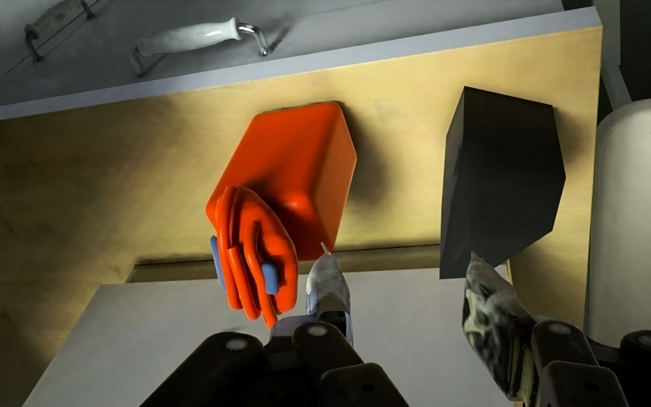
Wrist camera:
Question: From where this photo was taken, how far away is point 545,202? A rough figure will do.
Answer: About 0.29 meters

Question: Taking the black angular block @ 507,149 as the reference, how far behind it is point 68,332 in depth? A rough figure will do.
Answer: About 0.40 meters

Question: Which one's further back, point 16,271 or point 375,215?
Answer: Point 16,271

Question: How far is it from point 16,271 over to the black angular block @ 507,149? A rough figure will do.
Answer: About 0.58 meters

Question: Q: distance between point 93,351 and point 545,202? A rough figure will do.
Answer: About 0.38 meters

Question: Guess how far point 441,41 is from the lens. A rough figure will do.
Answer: About 0.34 meters

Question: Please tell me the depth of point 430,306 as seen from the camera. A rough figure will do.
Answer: About 0.38 meters

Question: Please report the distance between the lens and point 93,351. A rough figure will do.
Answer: About 0.45 meters

